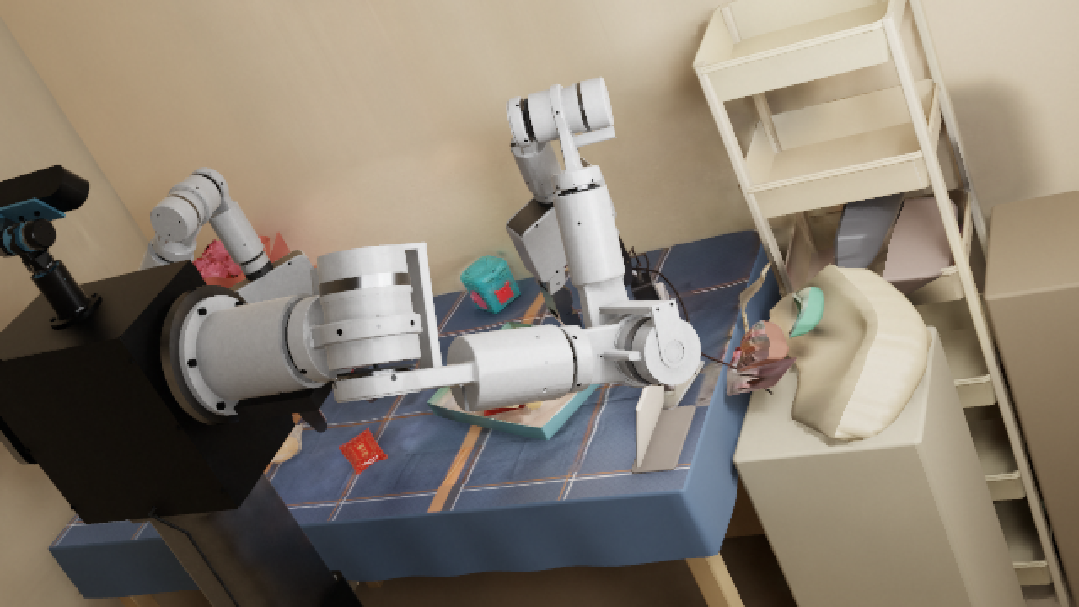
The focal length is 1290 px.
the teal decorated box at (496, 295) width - 9 centimeters
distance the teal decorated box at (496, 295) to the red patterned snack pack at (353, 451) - 42 centimeters
